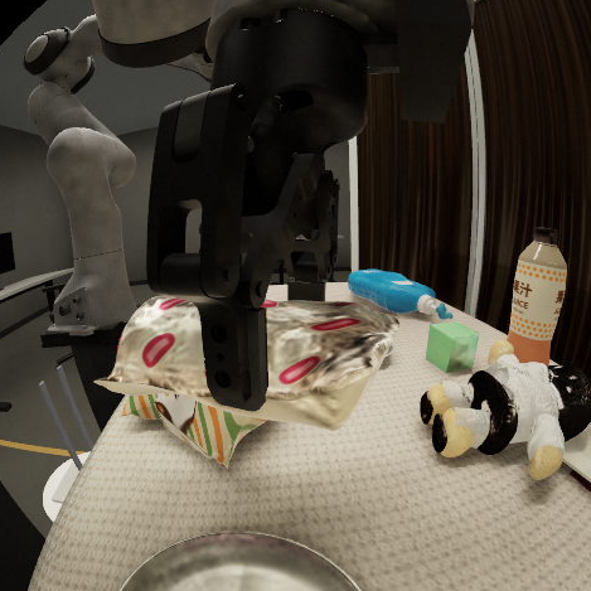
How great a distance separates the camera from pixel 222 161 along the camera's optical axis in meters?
0.068

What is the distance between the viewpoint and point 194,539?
0.424 ft

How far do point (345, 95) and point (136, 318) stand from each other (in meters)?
0.140

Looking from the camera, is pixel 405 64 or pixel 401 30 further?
pixel 405 64

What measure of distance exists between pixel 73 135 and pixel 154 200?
0.519 m

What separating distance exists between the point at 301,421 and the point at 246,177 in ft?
0.322

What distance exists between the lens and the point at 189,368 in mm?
121

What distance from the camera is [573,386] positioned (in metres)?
0.173

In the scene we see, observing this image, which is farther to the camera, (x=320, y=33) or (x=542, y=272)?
(x=542, y=272)

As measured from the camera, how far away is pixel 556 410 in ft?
0.555

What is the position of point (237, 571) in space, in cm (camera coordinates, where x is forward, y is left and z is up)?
(11.9, 3.9, -15.3)

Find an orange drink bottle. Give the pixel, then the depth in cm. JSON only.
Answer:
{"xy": [542, 305], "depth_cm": 24.3}

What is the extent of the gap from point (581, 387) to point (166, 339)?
31.5cm

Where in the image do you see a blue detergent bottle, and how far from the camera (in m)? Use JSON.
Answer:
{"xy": [378, 292], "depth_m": 0.607}

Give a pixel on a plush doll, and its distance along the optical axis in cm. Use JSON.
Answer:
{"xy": [504, 408], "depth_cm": 18.3}

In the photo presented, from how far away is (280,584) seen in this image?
0.111m

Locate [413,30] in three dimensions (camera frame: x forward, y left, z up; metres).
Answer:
(0.071, -0.036, 0.094)

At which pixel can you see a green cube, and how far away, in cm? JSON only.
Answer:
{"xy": [453, 338], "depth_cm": 32.6}

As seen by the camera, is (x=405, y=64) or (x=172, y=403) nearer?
(x=405, y=64)

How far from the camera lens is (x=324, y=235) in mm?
157

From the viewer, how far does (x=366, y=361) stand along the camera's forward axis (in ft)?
0.310
